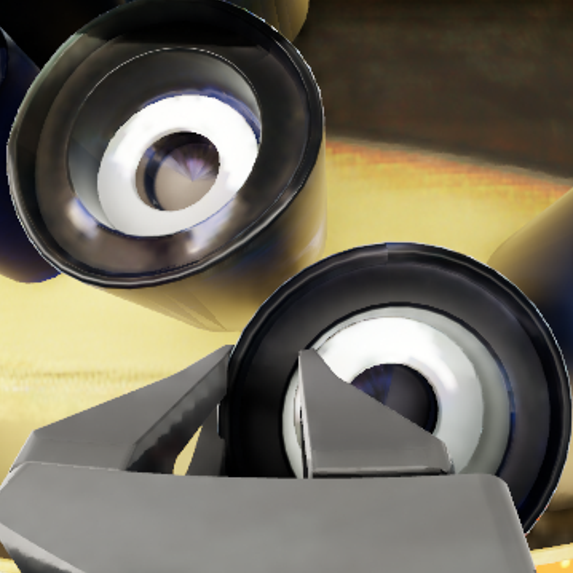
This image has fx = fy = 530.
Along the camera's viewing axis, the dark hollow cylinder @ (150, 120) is 172 millimetres out.
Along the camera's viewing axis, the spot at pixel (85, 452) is 67 millimetres out.
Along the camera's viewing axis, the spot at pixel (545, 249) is 161 millimetres out.
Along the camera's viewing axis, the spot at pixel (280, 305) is 129 millimetres out.
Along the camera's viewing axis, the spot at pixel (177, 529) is 58 millimetres out.
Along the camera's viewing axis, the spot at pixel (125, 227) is 164 millimetres out.
